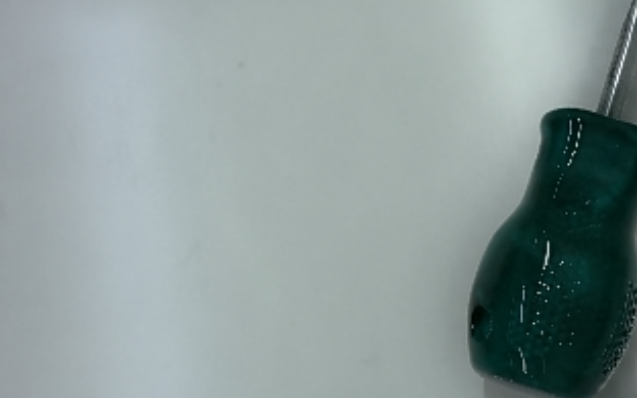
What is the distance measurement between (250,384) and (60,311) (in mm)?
54

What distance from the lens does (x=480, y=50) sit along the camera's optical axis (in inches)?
9.45

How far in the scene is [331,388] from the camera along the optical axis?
0.231 m

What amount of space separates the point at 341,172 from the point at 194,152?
0.039 m

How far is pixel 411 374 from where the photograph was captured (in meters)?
0.227

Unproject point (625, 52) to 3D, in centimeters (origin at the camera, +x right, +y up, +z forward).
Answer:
(6.8, 3.3, 21.4)

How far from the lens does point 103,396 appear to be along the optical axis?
0.246m

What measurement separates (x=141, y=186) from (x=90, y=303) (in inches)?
1.24

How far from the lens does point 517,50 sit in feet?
0.779

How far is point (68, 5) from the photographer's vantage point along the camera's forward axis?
0.275 m

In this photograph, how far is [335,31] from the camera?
25.2 centimetres

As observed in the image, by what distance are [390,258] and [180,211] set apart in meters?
0.056

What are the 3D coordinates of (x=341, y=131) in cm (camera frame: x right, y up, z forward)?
(0.6, 1.7, 24.5)

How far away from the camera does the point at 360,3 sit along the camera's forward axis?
252 millimetres

